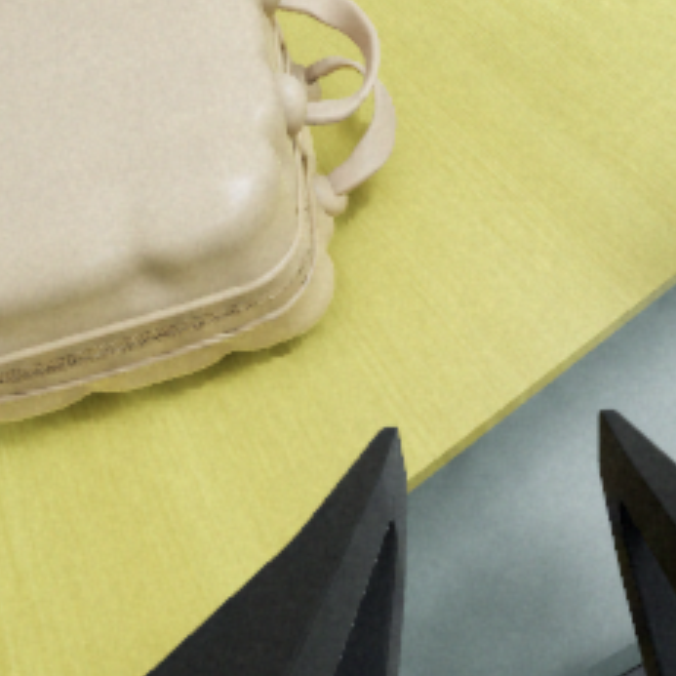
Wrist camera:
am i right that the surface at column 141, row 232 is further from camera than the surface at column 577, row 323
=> no
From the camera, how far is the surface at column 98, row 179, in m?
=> 0.293
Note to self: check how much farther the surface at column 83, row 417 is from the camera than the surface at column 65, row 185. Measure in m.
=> 0.122
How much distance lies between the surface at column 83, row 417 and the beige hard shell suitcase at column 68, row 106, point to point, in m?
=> 0.191
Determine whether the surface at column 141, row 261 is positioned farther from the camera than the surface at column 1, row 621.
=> no
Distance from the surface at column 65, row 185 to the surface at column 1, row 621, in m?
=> 0.231
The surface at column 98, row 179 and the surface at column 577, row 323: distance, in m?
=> 0.275
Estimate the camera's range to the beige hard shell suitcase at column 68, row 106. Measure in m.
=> 0.320
